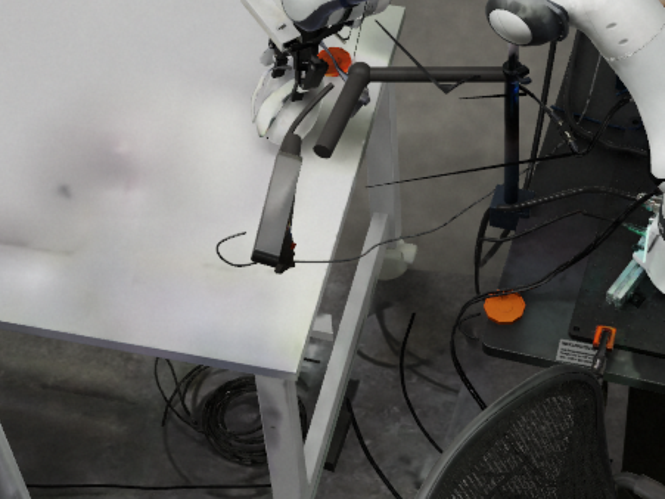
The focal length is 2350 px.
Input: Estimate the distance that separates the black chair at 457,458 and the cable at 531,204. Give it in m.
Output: I'd say 0.63m.
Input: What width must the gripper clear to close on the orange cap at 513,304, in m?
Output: The orange cap at 513,304: about 0.06m.
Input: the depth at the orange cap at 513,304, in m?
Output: Somewhere near 3.68m.
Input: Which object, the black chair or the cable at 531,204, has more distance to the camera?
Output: The cable is deeper.
